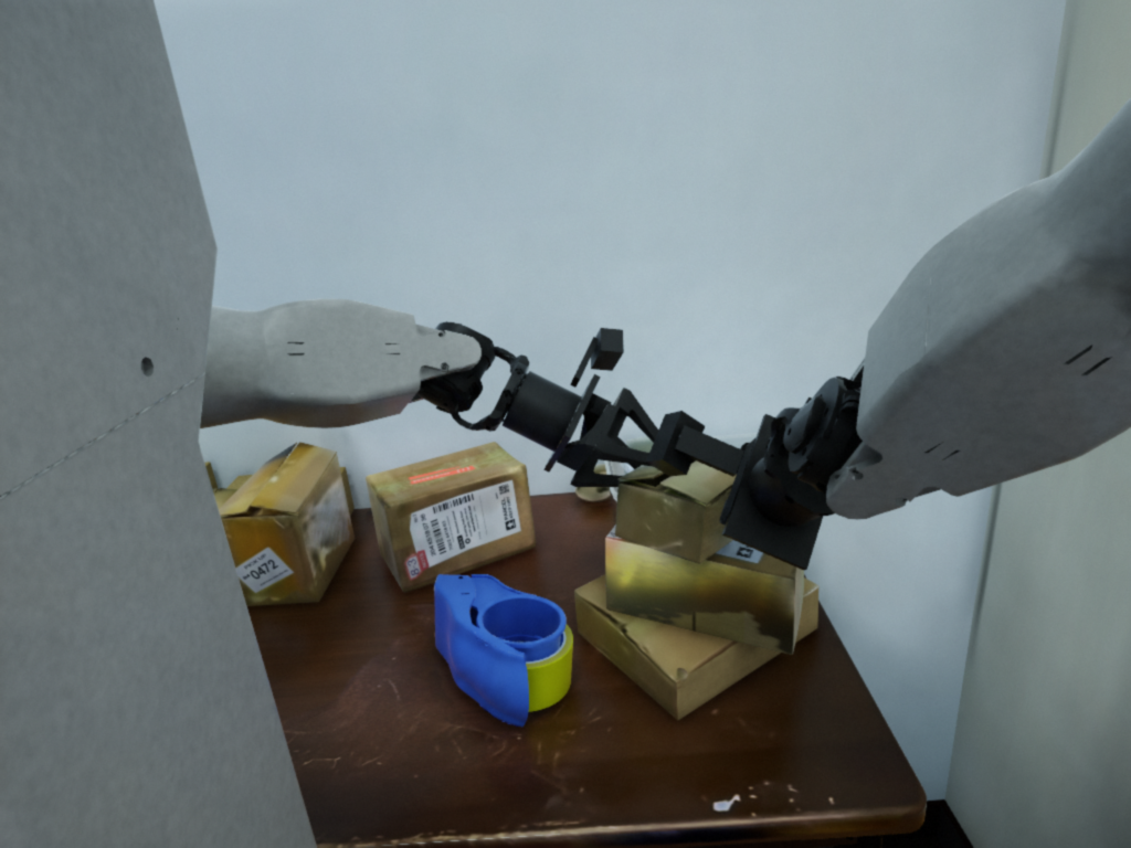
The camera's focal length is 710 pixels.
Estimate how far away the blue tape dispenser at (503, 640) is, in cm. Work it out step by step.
Physical size ≈ 13.0 cm
Opposite edges: (503, 584), (503, 721)
Size in pixels = 721 - 584 = 137 px
Distance from the camera = focal length × physical size / size in pixels = 710 × 13.0 / 137 = 67.4 cm
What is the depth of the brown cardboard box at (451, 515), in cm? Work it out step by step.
Physical size ≈ 19.0 cm
Opposite edges: (376, 536), (530, 495)
Size in pixels = √((530 - 376)² + (536 - 495)²) = 159 px
Distance from the camera = focal length × physical size / size in pixels = 710 × 19.0 / 159 = 84.8 cm
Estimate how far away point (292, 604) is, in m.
0.825
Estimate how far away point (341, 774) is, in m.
0.589
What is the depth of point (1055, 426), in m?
0.314
